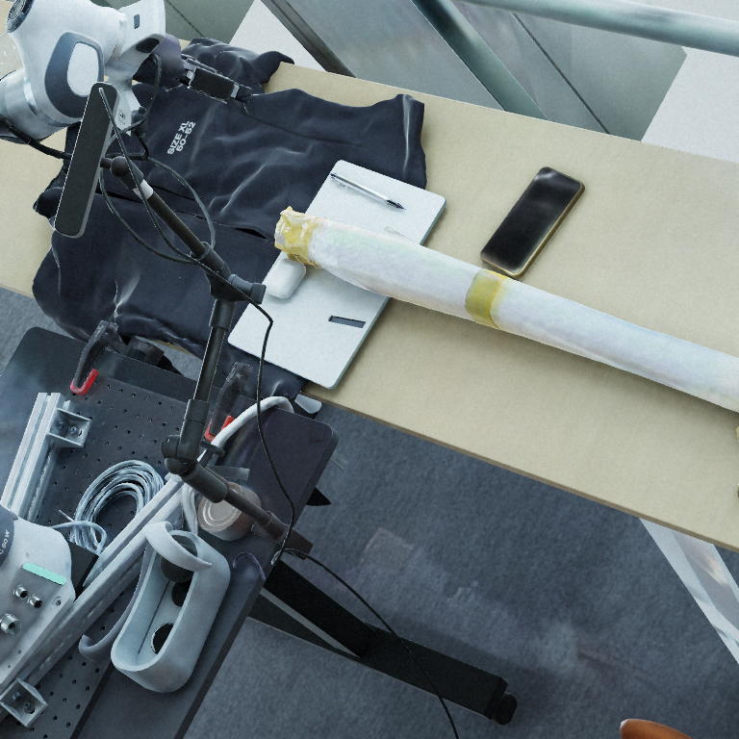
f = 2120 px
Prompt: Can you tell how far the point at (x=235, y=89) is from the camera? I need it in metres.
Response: Around 2.89 m.

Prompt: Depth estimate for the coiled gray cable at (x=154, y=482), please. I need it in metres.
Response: Somewhere near 2.77 m.

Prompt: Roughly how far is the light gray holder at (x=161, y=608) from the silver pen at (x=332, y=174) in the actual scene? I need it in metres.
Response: About 0.65 m, straight-line.

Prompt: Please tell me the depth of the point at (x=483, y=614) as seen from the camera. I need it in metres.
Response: 3.34 m or so.

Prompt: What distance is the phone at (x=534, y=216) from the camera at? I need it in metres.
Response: 2.72 m or so.

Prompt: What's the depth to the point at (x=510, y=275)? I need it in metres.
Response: Around 2.71 m.

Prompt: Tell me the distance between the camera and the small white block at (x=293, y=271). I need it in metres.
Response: 2.84 m.

